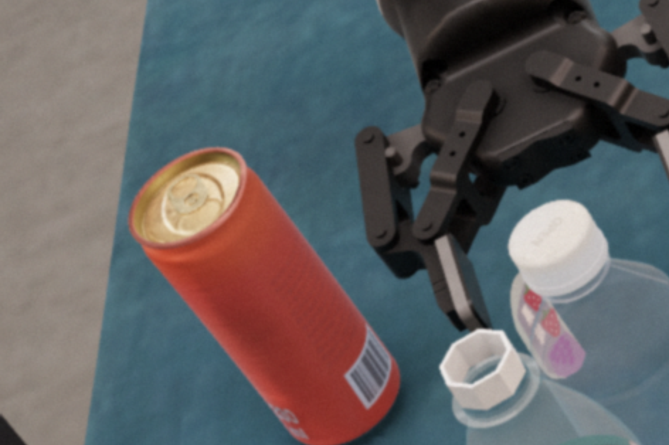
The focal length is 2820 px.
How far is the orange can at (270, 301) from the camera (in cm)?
127.2
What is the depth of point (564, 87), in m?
1.08
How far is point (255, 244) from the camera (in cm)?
117.6
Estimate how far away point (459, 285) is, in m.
1.05
